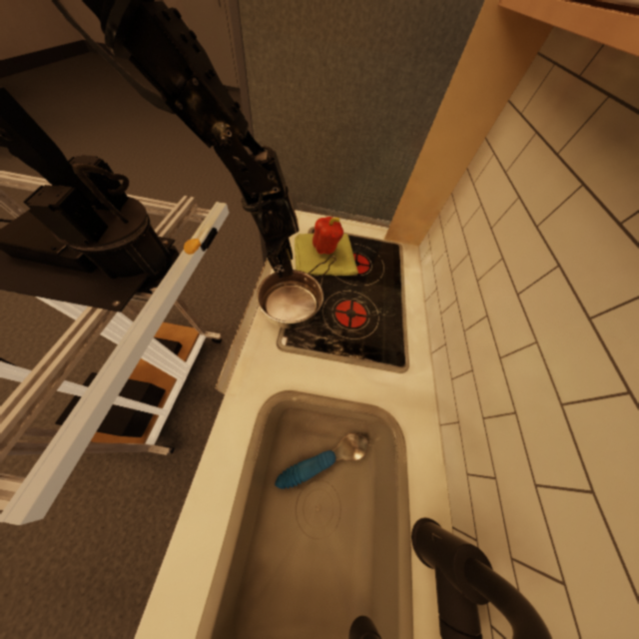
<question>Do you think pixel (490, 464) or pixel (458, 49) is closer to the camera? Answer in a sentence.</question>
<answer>Pixel (490, 464) is closer.</answer>
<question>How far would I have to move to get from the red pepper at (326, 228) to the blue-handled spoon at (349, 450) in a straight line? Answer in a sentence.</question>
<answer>It comes to 0.342 m.</answer>
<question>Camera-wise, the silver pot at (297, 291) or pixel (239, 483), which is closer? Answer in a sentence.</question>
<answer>Pixel (239, 483) is nearer.</answer>
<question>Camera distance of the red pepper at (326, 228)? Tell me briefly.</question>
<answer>Roughly 0.355 m.</answer>
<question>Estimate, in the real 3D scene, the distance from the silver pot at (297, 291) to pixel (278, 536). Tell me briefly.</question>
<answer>~0.323 m</answer>
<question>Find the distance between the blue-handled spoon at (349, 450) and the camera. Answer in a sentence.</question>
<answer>Its depth is about 0.311 m.</answer>
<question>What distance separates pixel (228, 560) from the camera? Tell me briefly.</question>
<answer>Around 0.197 m.</answer>
